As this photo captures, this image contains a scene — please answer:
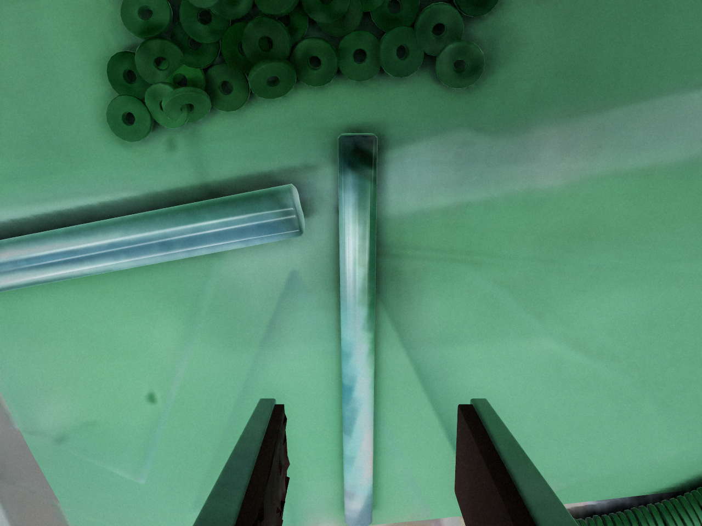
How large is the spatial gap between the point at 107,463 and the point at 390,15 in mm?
151

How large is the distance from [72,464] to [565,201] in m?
0.163

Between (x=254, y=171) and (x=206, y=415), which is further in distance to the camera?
(x=206, y=415)

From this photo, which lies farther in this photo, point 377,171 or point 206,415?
point 206,415

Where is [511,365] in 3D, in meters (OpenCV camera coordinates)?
(0.046, 0.029, 0.145)

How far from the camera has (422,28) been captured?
0.105 m

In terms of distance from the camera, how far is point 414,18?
10.5 centimetres

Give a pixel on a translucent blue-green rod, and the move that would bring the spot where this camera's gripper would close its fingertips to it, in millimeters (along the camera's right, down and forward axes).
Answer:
(356,146), offset (-4, -67, 2)

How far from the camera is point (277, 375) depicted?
14.6cm

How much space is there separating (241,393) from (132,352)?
3.2 centimetres

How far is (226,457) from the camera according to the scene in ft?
0.520

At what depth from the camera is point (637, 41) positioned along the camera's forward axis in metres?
0.110

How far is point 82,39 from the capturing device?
10.9 cm

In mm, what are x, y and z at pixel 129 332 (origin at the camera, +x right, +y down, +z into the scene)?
(-61, 19, 140)

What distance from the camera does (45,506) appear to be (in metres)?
0.168

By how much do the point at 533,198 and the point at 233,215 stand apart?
0.072m

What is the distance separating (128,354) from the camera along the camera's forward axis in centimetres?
14.3

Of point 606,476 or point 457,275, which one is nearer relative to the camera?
point 457,275
